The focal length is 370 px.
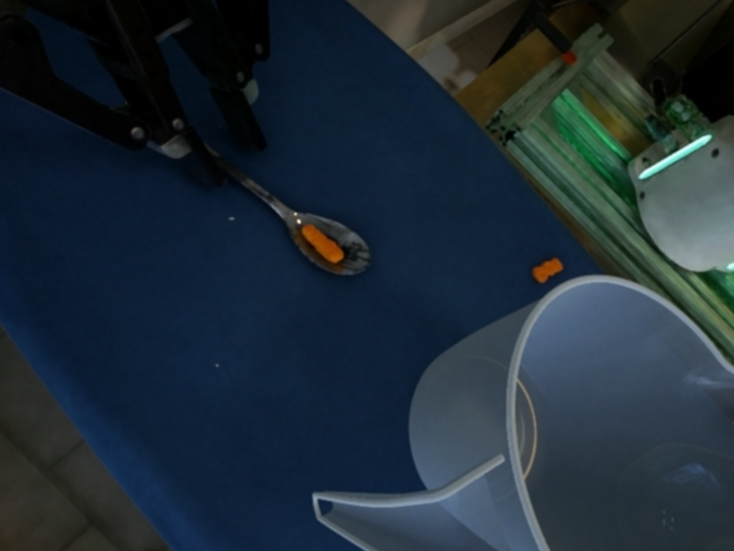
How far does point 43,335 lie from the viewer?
0.627 ft

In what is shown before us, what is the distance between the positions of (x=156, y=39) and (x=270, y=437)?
19.3 centimetres

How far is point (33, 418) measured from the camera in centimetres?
93.1

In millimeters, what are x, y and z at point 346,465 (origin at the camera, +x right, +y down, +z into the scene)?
(-11, 106, 207)

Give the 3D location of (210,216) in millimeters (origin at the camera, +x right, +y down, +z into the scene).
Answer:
(-91, -35, 227)

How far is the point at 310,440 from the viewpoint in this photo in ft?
0.68

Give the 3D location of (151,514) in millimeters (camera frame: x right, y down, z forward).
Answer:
(-101, 113, 185)

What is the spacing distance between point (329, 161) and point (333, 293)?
95mm

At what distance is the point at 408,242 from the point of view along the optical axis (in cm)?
25.9

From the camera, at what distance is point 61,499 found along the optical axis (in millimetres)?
902

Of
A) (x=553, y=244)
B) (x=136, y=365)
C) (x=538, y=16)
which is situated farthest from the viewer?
(x=538, y=16)

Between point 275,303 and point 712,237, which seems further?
point 712,237

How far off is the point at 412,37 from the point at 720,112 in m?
1.13

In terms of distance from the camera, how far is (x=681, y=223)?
0.37 metres

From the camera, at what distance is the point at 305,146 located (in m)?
0.26

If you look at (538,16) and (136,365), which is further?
(538,16)

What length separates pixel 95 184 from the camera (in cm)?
21.6

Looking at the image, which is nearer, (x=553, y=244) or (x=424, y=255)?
(x=424, y=255)

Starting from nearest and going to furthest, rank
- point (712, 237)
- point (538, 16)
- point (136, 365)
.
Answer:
point (136, 365) → point (712, 237) → point (538, 16)

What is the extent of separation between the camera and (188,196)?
22.7 centimetres

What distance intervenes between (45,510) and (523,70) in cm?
129.5

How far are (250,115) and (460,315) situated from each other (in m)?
0.18

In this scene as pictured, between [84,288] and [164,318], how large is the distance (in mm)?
40
